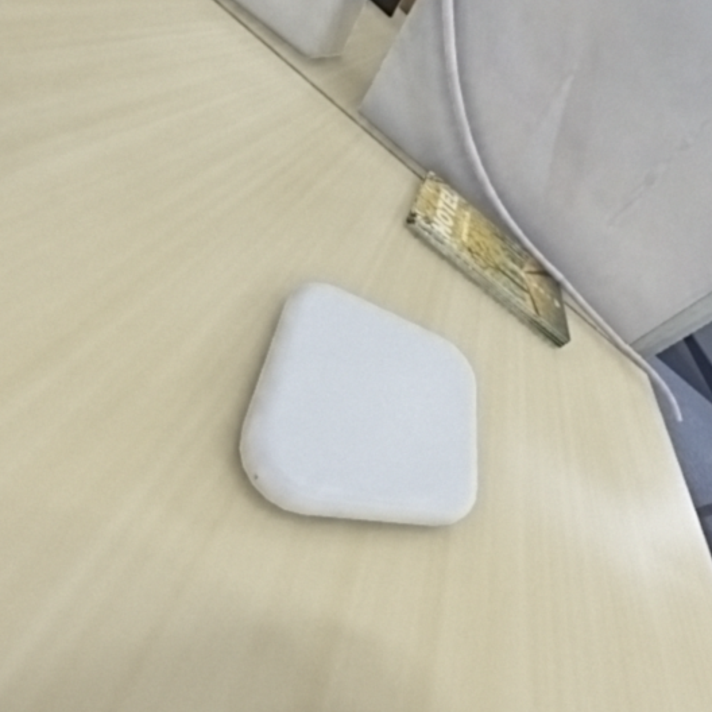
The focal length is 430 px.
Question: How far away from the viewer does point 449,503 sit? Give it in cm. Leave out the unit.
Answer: 8.1

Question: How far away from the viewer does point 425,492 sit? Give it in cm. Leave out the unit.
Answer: 7.9

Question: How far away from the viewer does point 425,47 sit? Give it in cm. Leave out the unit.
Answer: 19.9

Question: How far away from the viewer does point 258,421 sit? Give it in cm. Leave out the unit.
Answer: 7.1

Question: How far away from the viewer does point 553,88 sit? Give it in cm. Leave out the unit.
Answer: 19.4

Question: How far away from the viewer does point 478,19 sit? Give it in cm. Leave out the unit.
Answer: 19.0

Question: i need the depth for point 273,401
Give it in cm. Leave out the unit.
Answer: 7.5

